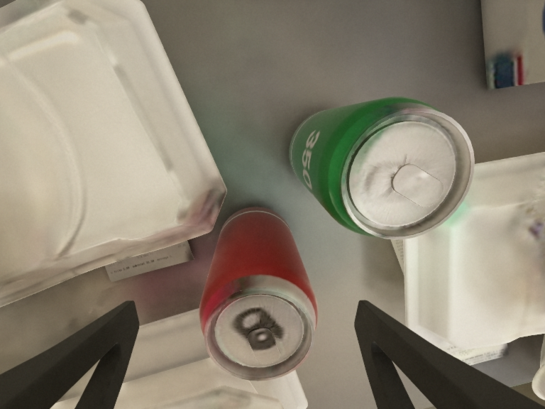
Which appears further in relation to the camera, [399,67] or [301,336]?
[399,67]

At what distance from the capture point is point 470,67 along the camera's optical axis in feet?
0.72

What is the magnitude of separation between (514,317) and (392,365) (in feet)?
0.59

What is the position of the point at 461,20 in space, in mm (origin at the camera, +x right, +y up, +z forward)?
(142, 139, 210)

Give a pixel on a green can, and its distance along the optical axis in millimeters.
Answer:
(387, 180), 115 millimeters

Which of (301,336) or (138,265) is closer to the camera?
(301,336)

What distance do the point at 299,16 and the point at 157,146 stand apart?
0.487 feet

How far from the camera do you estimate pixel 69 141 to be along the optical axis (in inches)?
5.34

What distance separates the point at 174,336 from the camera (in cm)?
20.2

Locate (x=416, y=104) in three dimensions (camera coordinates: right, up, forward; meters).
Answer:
(0.058, 0.041, 0.112)

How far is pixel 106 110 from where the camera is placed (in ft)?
0.43

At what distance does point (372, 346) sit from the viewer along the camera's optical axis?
96 mm

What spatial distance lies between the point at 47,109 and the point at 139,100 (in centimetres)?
4.8

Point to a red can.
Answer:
[240, 324]

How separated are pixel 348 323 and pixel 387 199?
0.691 feet

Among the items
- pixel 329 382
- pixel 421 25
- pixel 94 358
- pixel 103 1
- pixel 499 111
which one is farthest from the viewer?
pixel 329 382

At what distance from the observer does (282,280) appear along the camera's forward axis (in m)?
0.13

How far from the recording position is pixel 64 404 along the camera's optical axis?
183 mm

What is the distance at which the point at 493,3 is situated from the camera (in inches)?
7.77
